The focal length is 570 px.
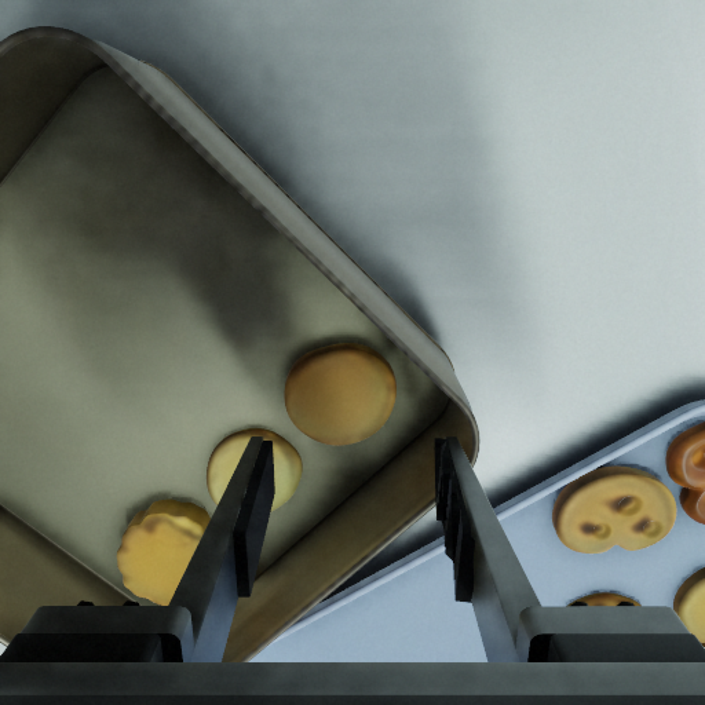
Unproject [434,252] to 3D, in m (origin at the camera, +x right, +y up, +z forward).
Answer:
(0.031, 0.038, 0.218)

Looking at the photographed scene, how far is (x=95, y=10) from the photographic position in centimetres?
19.3

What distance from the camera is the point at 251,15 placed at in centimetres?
19.4

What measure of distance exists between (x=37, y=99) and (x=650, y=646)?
0.22 meters

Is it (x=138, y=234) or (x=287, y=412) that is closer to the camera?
(x=138, y=234)

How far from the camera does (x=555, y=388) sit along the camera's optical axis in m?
0.24

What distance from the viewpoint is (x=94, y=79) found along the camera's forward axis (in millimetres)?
196

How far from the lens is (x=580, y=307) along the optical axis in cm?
22.5

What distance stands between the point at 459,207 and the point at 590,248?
0.174 ft

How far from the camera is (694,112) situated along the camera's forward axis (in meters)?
0.20

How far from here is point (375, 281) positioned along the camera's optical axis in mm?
219

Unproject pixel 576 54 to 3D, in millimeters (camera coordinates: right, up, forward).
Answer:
(77, 103, 197)

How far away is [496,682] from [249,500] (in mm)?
80

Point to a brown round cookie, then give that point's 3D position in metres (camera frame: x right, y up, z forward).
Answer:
(365, 384), at (0.005, -0.012, 0.219)

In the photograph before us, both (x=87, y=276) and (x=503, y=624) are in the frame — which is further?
(x=87, y=276)

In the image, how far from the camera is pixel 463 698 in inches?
3.03

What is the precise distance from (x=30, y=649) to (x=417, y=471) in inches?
5.86

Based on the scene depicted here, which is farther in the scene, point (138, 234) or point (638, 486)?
point (638, 486)

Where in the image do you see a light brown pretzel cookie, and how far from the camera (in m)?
(621,504), 0.239 m
